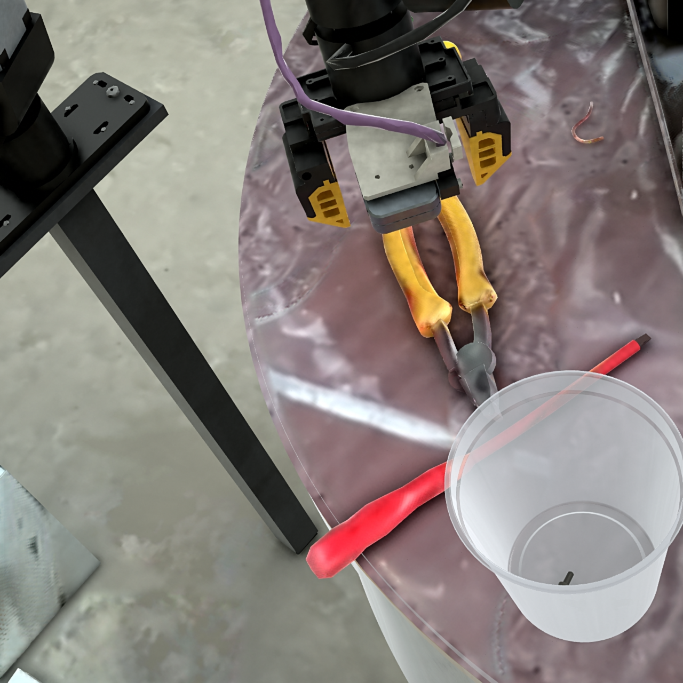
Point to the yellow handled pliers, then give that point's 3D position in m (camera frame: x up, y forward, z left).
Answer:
(465, 249), at (0.062, 0.774, -0.083)

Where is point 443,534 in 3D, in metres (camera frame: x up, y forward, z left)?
(-0.116, 0.692, -0.061)

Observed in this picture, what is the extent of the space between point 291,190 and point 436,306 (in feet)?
0.593

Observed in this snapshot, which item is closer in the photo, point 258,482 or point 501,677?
point 501,677

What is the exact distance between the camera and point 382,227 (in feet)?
2.167

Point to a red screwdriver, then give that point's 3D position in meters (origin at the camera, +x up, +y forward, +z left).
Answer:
(338,538), at (-0.117, 0.682, 0.002)

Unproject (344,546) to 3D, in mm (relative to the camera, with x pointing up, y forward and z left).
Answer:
(-121, 680, -2)

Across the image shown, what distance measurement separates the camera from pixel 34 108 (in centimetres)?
87.8

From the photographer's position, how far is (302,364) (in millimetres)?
783

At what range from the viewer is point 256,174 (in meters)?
0.888

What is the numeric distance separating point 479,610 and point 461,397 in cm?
14.1

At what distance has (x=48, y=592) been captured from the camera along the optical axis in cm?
152.6

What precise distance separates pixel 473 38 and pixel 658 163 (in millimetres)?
196

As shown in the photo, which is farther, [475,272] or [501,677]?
[475,272]

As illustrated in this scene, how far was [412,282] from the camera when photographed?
76.7cm

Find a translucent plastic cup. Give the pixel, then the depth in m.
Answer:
(568, 505), 0.681 m

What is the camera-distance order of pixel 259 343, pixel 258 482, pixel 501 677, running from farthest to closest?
1. pixel 258 482
2. pixel 259 343
3. pixel 501 677

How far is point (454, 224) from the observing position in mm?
791

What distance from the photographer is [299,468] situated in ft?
2.429

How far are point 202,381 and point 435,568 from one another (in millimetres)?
561
